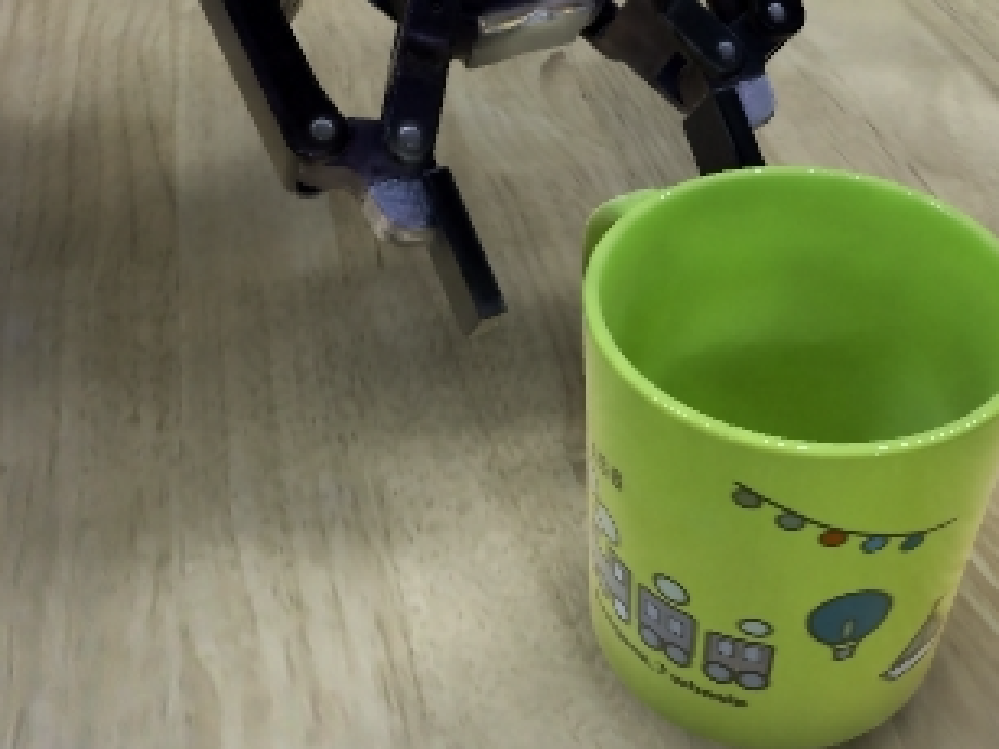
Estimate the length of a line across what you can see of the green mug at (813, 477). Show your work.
Actual size ≈ 12.4 cm
Opposite edges: (813, 166), (813, 748)
Apparent size = 748 - 166 = 582 px
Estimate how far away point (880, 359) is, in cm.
27.2
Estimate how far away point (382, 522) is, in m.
0.306
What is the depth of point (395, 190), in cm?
26.9
